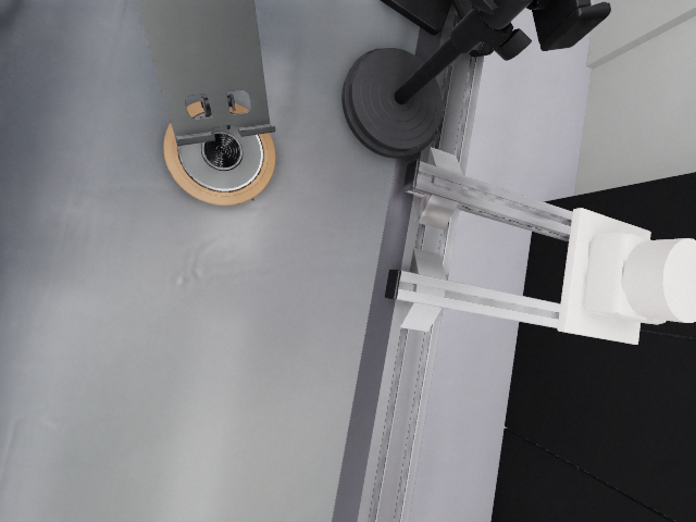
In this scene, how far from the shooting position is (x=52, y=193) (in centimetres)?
28.9

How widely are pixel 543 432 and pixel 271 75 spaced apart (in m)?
1.38

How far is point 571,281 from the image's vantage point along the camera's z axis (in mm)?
434

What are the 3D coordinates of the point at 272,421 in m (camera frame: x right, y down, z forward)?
(-0.071, 0.152, 0.344)

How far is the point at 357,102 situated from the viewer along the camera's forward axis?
0.36 meters

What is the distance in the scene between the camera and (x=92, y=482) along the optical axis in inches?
11.62

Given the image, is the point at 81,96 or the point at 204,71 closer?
the point at 204,71

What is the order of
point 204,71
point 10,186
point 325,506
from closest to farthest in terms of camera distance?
point 204,71 → point 10,186 → point 325,506

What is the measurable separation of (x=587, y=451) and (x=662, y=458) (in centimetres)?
20.1

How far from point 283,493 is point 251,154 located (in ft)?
1.05

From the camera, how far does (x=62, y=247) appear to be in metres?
0.29

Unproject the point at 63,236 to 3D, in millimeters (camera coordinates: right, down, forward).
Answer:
(-227, -20, 291)

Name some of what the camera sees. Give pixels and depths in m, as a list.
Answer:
- black clamp stand [373, 109]: 0.361 m

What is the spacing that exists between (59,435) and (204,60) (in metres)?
0.30

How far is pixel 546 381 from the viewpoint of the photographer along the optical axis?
1.26 m

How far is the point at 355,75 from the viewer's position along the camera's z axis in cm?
35.6

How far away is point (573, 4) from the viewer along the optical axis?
0.21 meters

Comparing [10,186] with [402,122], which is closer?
[10,186]
